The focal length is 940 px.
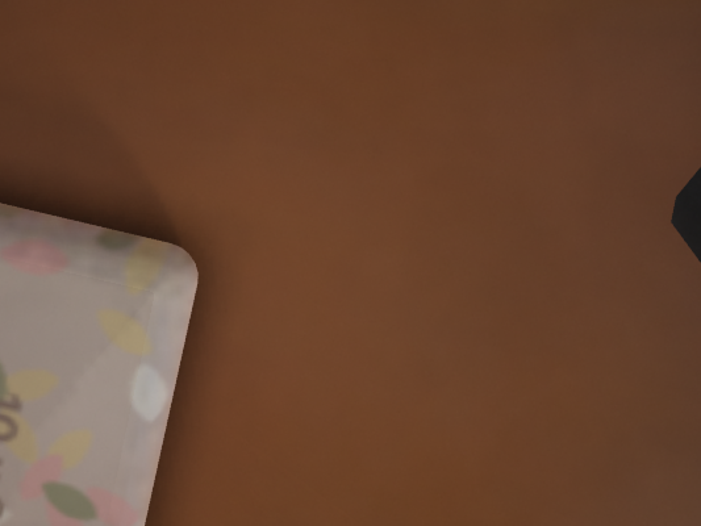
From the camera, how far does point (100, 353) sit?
0.562 ft

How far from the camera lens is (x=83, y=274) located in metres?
0.168

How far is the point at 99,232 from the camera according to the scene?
17.6 centimetres

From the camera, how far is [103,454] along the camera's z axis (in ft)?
0.577

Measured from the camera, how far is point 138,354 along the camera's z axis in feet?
0.562

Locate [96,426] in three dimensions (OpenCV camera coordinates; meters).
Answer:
(-0.047, 0.031, 0.175)

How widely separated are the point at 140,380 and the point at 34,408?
0.80 inches

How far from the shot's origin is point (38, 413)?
0.174 meters

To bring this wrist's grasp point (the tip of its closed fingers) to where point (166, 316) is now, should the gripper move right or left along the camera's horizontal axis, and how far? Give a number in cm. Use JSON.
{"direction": "left", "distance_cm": 3.0}

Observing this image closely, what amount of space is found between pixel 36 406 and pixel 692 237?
0.410ft

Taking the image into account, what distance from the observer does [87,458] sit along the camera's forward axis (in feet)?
0.578

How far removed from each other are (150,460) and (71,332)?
1.20 inches

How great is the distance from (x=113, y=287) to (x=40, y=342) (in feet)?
0.057

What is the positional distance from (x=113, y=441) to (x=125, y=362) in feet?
0.052

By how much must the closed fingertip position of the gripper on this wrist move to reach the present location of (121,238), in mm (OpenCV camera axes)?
(-39, 16, 68)

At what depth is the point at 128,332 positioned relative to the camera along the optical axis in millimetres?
170

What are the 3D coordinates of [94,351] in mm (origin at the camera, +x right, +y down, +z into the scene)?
(-47, 16, 171)

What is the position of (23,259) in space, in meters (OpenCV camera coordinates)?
(-0.058, -0.001, 0.167)

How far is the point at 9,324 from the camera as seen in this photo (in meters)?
0.170

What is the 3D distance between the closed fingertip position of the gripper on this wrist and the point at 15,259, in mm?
84
